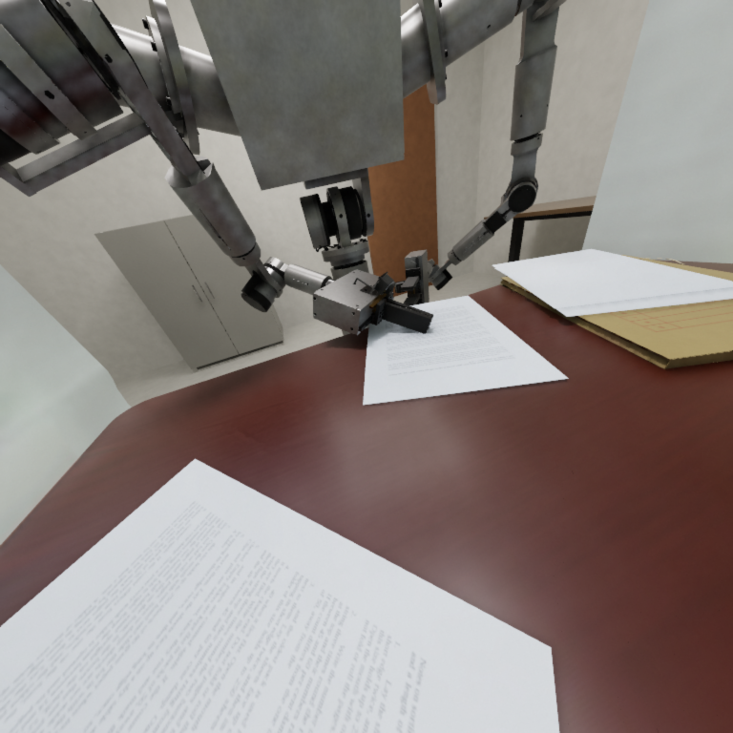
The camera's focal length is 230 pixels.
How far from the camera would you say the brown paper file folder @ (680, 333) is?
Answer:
The brown paper file folder @ (680, 333) sits about 242 mm away.
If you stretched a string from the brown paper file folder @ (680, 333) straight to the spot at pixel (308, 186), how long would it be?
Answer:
They're about 603 mm apart.
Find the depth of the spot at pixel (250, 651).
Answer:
Maybe 119 mm.
